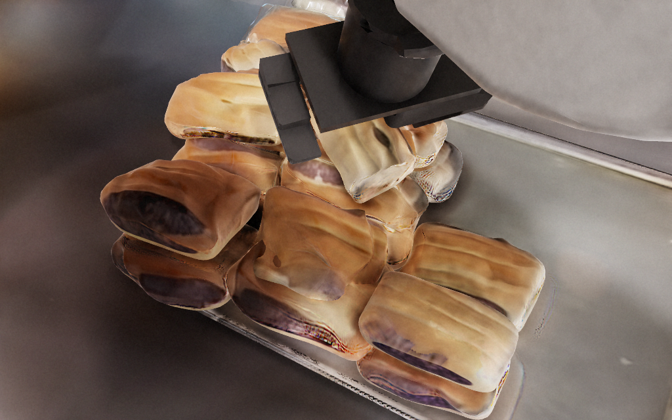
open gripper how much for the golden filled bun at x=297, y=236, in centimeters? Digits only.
10.5

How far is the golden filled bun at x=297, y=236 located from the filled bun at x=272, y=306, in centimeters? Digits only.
5.5

